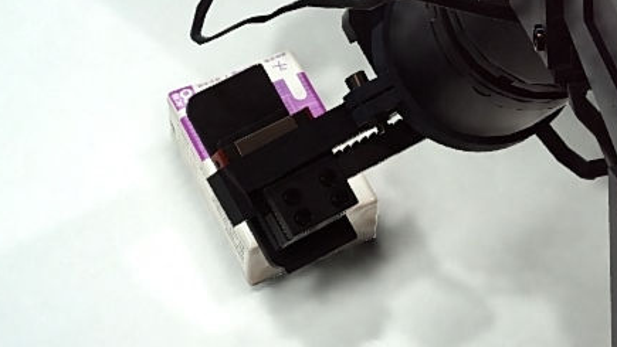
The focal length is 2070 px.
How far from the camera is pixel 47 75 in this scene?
0.812 metres

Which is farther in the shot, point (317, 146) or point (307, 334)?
point (307, 334)

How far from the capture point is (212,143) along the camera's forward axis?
2.072ft

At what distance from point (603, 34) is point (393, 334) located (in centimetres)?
35.5

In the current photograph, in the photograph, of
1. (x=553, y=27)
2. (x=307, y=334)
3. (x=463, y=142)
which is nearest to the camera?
(x=553, y=27)

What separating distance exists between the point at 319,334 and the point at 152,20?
0.157 meters

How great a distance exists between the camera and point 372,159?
0.624 meters

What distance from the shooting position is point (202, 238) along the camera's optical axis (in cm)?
77.2

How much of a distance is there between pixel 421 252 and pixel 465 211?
0.082 ft

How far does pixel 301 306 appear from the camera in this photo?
2.483 feet

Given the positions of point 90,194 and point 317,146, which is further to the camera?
point 90,194

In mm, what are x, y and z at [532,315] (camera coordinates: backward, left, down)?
(-756, -82, 52)

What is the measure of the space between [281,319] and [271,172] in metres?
0.152

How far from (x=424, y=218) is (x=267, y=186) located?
0.547ft

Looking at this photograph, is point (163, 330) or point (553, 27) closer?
point (553, 27)

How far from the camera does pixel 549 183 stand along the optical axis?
2.583 ft

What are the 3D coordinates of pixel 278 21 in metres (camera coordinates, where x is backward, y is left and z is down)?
(-0.828, 0.012, -0.061)

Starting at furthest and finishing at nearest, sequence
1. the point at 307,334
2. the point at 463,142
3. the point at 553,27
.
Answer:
1. the point at 307,334
2. the point at 463,142
3. the point at 553,27

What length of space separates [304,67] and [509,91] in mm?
253

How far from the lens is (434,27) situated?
22.69 inches

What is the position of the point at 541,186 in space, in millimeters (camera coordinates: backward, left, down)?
(-787, -88, 5)

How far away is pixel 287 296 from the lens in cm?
75.9

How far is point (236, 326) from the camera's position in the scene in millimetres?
752
